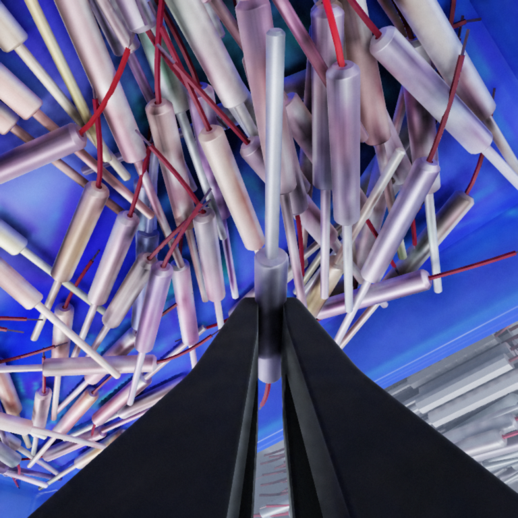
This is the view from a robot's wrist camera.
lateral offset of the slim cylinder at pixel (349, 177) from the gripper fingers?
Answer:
0.016 metres right.
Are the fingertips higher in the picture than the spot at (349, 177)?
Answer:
No.
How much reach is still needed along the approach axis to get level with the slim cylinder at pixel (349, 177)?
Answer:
0.016 metres.
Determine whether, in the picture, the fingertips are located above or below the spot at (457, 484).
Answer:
Above.
